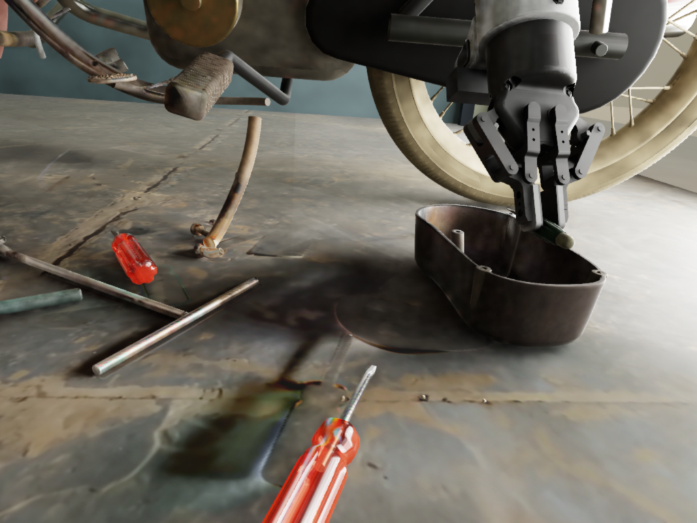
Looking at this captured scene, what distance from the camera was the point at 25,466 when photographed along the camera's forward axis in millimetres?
269

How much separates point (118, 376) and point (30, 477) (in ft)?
0.306

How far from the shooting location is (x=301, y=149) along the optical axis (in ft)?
4.457

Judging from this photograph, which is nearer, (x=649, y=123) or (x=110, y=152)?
(x=649, y=123)

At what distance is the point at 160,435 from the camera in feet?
0.979

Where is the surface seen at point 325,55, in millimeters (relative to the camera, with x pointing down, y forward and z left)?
(-283, 673, 32)

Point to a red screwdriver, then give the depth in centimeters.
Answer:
(131, 248), 50.6 centimeters

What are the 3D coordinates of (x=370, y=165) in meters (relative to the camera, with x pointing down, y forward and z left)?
(-0.237, 1.209, -0.055)

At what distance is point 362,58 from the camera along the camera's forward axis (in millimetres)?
666

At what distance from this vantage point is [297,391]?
349mm

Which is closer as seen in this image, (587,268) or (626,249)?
(587,268)

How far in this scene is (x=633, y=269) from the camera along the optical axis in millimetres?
639

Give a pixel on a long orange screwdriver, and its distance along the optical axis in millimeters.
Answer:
(308, 478), 242 millimeters

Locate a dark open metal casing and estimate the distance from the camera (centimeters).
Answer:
(487, 257), 61.0 centimeters

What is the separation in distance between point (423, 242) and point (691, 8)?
2.365 ft

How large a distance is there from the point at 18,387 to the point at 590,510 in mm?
364

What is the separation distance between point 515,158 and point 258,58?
1.350ft

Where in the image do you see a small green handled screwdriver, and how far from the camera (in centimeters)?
[562, 240], 39.4 centimeters

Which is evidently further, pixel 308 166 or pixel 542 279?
pixel 308 166

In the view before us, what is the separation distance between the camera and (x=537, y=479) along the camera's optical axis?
0.288m

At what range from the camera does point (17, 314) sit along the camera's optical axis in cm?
41.9
